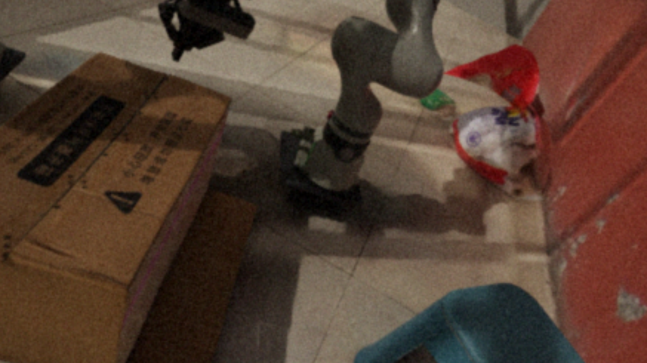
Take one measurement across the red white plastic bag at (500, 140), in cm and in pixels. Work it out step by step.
Real span ≈ 57.9 cm
Edges: (485, 56), (510, 195)
Apparent span = √((510 − 485)² + (195 − 56)²) = 141 px
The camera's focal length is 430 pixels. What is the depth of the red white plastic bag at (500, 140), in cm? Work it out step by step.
Distance = focal length × real span / apparent span = 430 × 57.9 / 141 = 176.6 cm
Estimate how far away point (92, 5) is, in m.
1.566
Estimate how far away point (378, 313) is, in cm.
102.3
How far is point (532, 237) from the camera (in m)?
1.535
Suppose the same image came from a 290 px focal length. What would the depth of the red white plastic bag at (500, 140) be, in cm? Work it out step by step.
Distance = focal length × real span / apparent span = 290 × 57.9 / 141 = 119.1 cm
